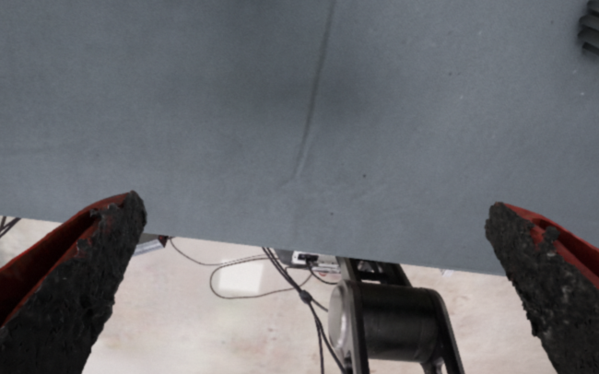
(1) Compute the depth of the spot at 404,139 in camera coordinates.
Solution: 24.1 centimeters
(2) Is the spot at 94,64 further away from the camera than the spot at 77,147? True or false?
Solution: False
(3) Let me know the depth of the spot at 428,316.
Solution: 60.8 centimeters
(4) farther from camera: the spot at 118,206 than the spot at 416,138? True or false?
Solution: False
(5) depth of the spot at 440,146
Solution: 24.5 centimeters
